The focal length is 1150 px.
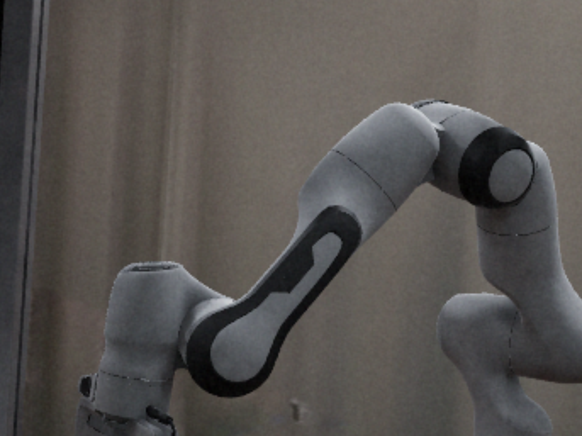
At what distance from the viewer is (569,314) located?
1558 millimetres

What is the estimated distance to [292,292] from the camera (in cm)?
129.1

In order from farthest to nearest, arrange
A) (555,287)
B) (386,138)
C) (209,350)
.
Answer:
1. (555,287)
2. (386,138)
3. (209,350)

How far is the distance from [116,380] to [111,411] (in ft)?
0.117

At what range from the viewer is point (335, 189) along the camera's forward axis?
1.348 metres

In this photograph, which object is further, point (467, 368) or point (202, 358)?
point (467, 368)

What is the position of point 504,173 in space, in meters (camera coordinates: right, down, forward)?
(0.257, -0.053, 1.376)

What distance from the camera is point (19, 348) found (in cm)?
66.3

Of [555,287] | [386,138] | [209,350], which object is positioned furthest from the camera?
[555,287]

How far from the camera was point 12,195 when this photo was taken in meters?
0.632

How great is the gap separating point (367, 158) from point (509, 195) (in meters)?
0.184

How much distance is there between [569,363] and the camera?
1.561 metres

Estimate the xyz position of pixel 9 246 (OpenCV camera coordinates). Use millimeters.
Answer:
(-153, 16, 634)

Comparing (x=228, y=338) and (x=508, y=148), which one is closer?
(x=228, y=338)

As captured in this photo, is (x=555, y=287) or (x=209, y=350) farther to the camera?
(x=555, y=287)

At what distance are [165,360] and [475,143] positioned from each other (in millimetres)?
451

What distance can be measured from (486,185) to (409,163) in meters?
0.096

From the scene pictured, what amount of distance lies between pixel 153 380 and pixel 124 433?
0.073 meters

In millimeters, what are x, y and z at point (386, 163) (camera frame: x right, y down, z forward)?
(112, -64, 1362)

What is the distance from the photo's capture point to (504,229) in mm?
1512

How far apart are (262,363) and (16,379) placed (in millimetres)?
635

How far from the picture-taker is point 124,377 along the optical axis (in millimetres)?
1323

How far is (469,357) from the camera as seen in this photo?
162.9 cm
